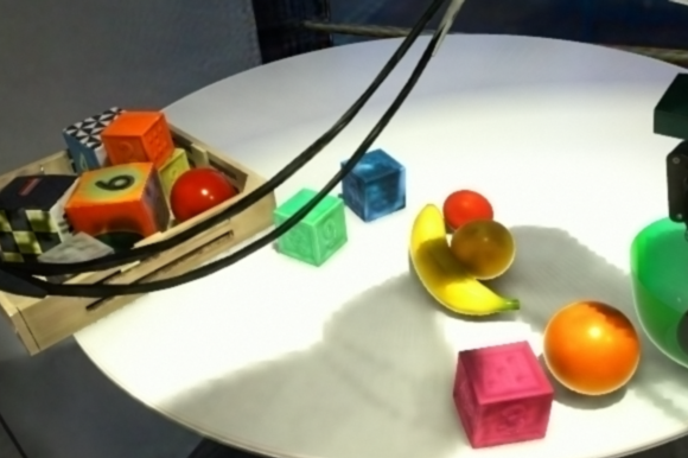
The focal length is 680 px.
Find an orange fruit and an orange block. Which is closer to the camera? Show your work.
Orange fruit: at (604, 351), depth ≈ 49.9 cm
Orange block: at (128, 132), depth ≈ 75.7 cm
Compare the depths: 49.9 < 75.7
Closer to the camera: orange fruit
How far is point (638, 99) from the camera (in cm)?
92.9
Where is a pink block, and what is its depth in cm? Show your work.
Pixel: (513, 387)
Edges: (495, 345), (511, 443)
Apparent span = √((511 − 495)² + (443 − 345)²) = 99 px
True span ≈ 7.5 cm
Depth = focal length × true span ÷ apparent span = 680 × 7.5 ÷ 99 = 51.5 cm
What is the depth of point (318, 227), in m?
0.686
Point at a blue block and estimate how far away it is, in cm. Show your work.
Pixel: (368, 178)
Edges: (354, 213), (400, 163)
Apparent span = √((400 − 354)² + (213 − 163)²) = 68 px
True span ≈ 7.6 cm
Depth = focal length × true span ÷ apparent span = 680 × 7.6 ÷ 68 = 76.0 cm
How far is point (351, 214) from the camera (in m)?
0.781
